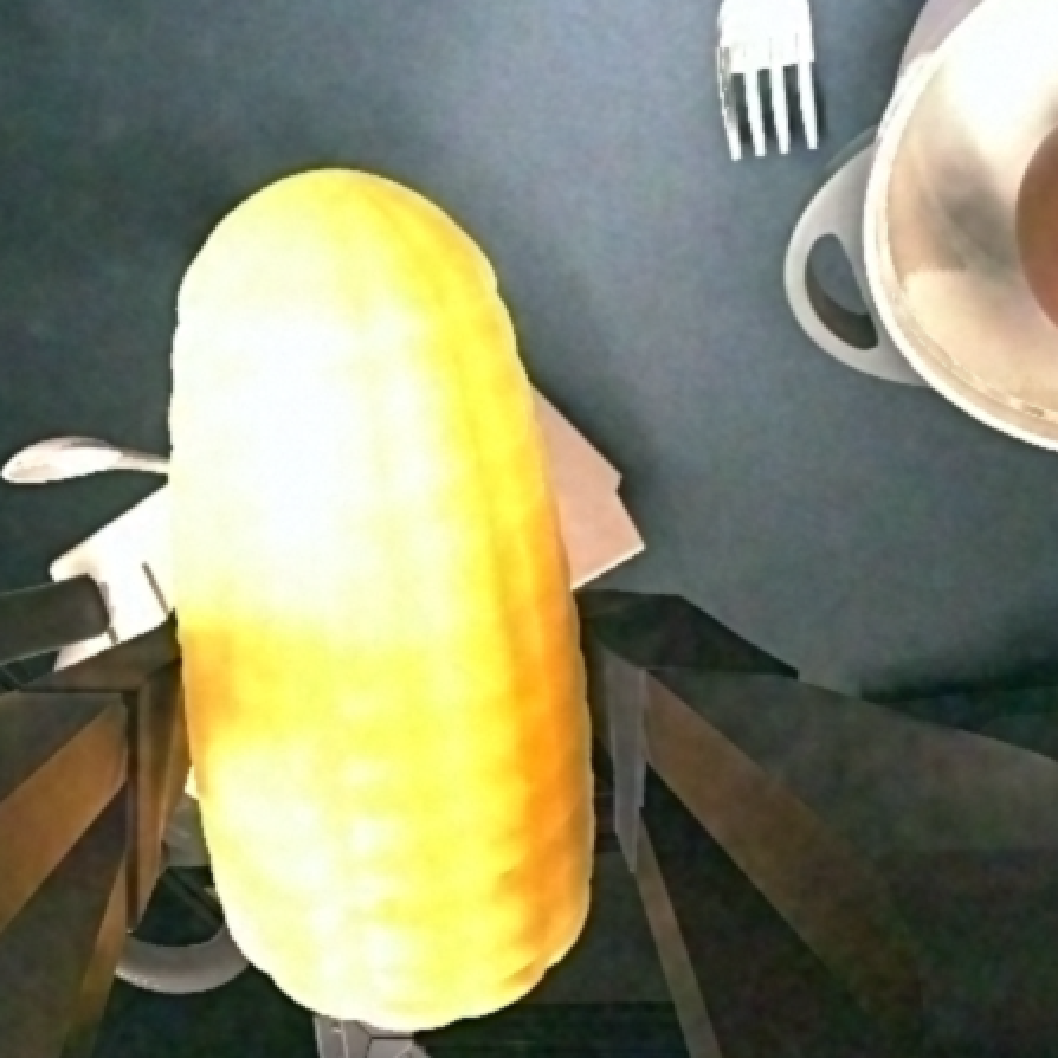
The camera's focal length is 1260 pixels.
**Judging by the image, how wide do you think the toy corn cob is (centimetres)? Number only.**
3.8

**Check the length of the toy corn cob. In centimetres, please. Number only.**
8.1

**I'd like to know the distance between the toy corn cob at (339, 751) and the spoon at (86, 453). In centimetres, please. Number only.**
22.7

**Please tell me the depth of the toy corn cob as seen from the camera. In centimetres, please. Number only.**
11.1

